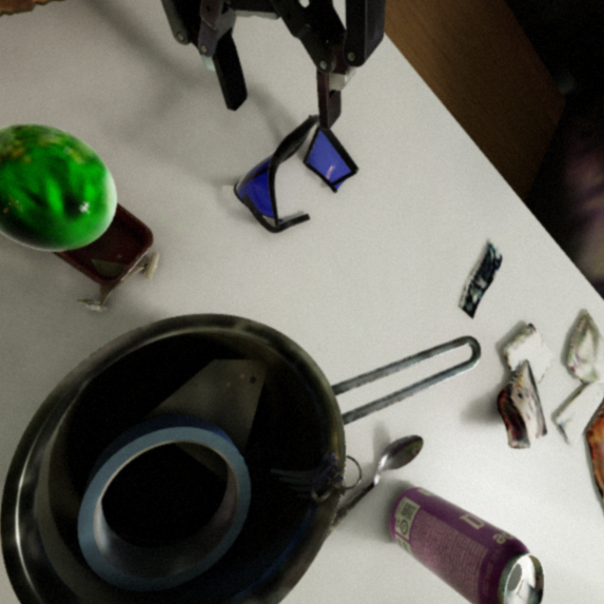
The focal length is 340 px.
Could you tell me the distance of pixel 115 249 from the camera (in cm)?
23.2

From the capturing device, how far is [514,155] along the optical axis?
1.823 metres

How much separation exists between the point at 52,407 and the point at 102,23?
0.284 meters

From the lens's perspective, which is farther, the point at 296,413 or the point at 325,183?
the point at 325,183

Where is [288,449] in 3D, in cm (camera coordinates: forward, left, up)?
(25.9, 1.1, -11.3)

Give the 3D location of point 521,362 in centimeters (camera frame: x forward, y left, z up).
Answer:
(47.8, -29.7, -8.3)

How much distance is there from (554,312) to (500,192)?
0.683 ft

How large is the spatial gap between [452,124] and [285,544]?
0.488 meters

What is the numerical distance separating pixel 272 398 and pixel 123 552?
5.44 inches

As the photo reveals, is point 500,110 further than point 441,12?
Yes

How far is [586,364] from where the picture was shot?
21.82 inches

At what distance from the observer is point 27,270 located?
0.747 ft

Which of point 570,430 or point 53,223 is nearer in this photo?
point 53,223

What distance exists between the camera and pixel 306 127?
280mm

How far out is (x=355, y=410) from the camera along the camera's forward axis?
0.231 metres

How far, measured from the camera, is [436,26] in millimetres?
1589

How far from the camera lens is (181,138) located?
0.284m
